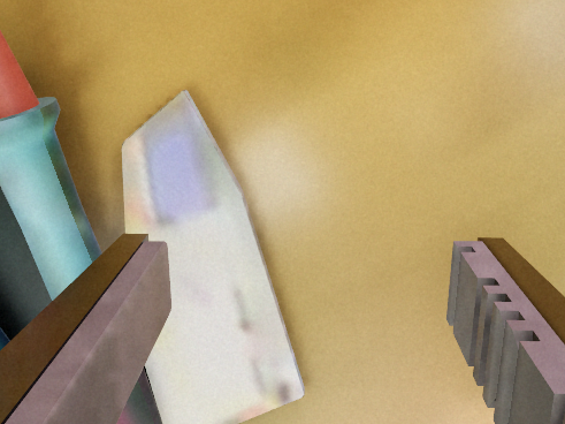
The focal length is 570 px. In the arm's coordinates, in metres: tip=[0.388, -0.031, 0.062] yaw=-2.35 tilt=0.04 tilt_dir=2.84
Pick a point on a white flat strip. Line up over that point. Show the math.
White flat strip: at (198, 207)
Where the gripper would land: (308, 192)
Error right in the picture ≈ -0.022 m
Error up in the picture ≈ -0.002 m
Picture right, in the arm's axes = (cos(yaw), sin(yaw)) = (cos(-2.35), sin(-2.35)) = (-0.703, -0.711)
Picture up, in the arm's axes = (-sin(yaw), cos(yaw)) = (0.711, -0.703)
Move = error right × picture right + error up × picture up = -0.022 × (-0.703, -0.711) + (-0.002) × (0.711, -0.703) = (0.014, 0.017) m
New position = tip + move = (0.388, -0.031) + (0.014, 0.017) = (0.402, -0.014) m
Length of the move = √(0.014² + 0.017²) = 0.022 m
Lined up already (within 0.02 m)? 0.022 ≥ 0.02, so no
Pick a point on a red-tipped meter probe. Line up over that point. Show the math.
Red-tipped meter probe: at (66, 241)
Where the gripper would land: (308, 192)
Error right in the picture ≈ -0.045 m
Error up in the picture ≈ -0.005 m
Picture right, in the arm's axes = (cos(yaw), sin(yaw)) = (cos(-2.35), sin(-2.35)) = (-0.703, -0.711)
Picture up, in the arm's axes = (-sin(yaw), cos(yaw)) = (0.711, -0.703)
Move = error right × picture right + error up × picture up = -0.045 × (-0.703, -0.711) + (-0.005) × (0.711, -0.703) = (0.028, 0.036) m
New position = tip + move = (0.388, -0.031) + (0.028, 0.036) = (0.416, 0.005) m
Length of the move = √(0.028² + 0.036²) = 0.046 m
Lined up already (within 0.02 m)? 0.046 ≥ 0.02, so no
